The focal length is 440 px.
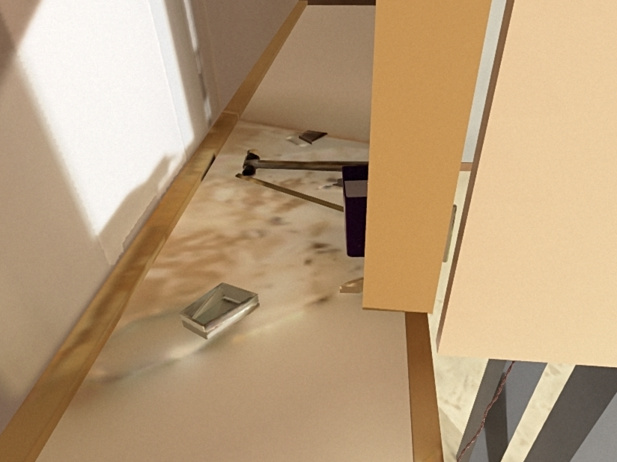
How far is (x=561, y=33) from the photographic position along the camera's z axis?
12.94 inches

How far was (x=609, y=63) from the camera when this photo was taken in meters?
0.338

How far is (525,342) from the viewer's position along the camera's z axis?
0.554m

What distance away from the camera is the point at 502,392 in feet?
5.523

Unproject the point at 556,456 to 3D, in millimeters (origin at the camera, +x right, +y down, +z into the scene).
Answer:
(649, 589, 1144)

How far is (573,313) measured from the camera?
512mm

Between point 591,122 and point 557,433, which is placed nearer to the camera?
point 591,122

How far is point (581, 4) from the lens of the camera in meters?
0.315

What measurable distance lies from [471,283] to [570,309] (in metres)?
0.124

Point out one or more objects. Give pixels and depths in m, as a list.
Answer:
- long brown wooden stick [311,199]: 0.687 m
- hammer [249,162]: 0.762 m
- small grey box [232,298]: 0.534 m

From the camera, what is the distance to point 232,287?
520 mm

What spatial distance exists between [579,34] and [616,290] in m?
0.301

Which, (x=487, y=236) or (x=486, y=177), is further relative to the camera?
(x=487, y=236)

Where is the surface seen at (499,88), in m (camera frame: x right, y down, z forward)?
(0.161, -0.120, 0.361)

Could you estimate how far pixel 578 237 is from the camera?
44.4 cm

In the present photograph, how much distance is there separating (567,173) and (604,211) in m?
0.063

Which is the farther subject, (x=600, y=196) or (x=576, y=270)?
(x=576, y=270)

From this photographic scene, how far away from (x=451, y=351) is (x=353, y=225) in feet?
0.716
